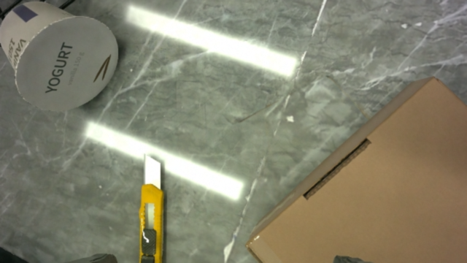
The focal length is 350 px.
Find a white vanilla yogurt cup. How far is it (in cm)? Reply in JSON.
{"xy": [44, 47], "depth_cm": 28.7}
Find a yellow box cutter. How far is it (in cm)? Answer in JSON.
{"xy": [152, 223], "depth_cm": 34.7}
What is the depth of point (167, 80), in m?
0.348
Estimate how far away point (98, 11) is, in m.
0.361
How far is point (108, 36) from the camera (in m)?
0.328
